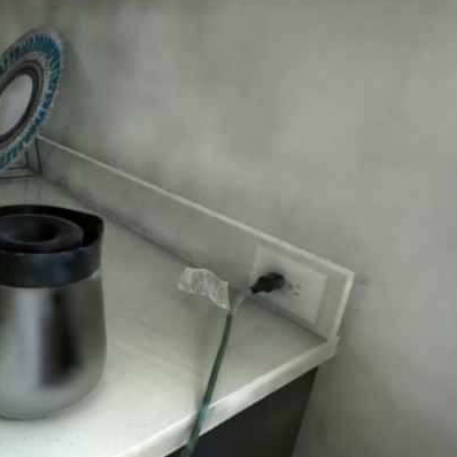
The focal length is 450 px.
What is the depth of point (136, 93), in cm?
92.1
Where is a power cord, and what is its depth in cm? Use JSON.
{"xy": [273, 279], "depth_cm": 66.0}
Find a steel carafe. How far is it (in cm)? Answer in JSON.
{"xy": [48, 301], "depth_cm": 40.1}
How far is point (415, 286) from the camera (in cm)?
56.0
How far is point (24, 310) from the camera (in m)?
0.397
